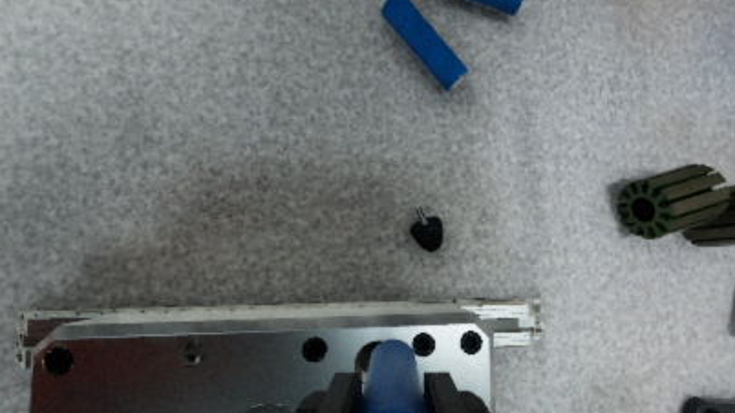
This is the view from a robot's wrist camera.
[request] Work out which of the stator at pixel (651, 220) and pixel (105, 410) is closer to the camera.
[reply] pixel (105, 410)
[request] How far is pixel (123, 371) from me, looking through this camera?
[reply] about 130 mm
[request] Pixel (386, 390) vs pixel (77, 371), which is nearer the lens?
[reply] pixel (386, 390)
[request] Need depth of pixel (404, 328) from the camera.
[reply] about 138 mm
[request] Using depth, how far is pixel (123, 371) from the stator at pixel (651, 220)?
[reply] about 283 mm
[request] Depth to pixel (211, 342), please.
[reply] about 134 mm
